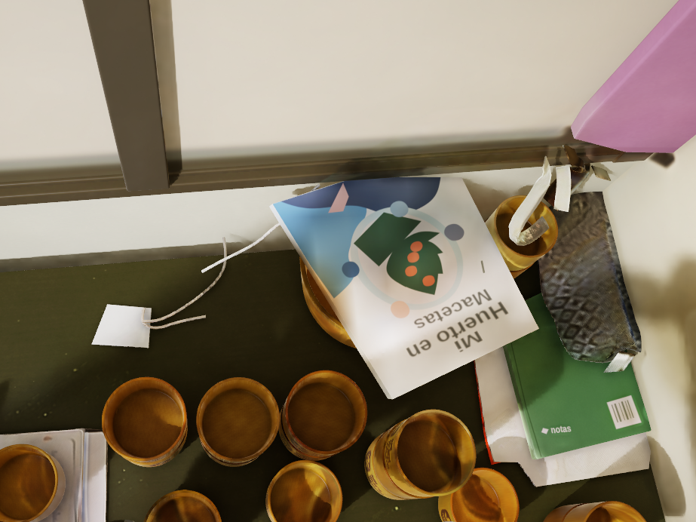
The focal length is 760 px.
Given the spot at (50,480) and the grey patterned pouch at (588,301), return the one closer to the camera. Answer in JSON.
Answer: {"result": "spot at (50,480)"}
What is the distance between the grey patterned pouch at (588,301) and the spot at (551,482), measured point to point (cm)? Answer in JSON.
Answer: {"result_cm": 23.6}
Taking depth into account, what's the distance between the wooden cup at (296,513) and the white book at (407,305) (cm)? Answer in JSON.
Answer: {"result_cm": 27.3}
